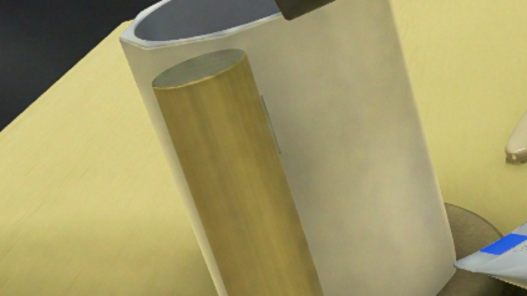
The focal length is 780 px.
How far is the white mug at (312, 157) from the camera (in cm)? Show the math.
Actual size: about 7.8 cm
Edges: (184, 207), (421, 115)
Apparent size = sqrt((421 - 184)^2 + (207 - 115)^2) = 254 px
Distance from the camera = focal length * actual size / apparent size = 780 * 7.8 / 254 = 24.0 cm
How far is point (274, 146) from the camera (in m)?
0.181
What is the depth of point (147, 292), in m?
0.315
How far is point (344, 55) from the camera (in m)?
0.211
